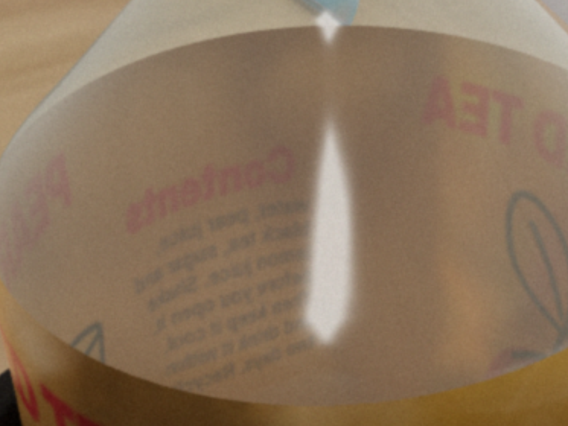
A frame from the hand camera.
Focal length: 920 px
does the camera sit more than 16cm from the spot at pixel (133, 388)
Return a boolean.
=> false
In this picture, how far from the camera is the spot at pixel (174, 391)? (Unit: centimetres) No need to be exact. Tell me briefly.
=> Roughly 6cm from the viewpoint.
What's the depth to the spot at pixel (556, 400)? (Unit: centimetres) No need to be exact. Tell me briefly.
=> 6cm, roughly.
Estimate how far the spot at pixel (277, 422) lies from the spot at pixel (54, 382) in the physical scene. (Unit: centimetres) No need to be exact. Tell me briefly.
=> Roughly 2cm.
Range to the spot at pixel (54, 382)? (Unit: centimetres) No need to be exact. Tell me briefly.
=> That's 7cm.
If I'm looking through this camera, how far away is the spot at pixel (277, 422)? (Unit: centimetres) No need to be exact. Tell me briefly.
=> Its depth is about 6cm.
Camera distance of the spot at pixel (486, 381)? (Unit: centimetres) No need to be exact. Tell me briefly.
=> Depth: 6cm.
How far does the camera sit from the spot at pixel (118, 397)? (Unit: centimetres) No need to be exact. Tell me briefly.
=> About 6cm from the camera.
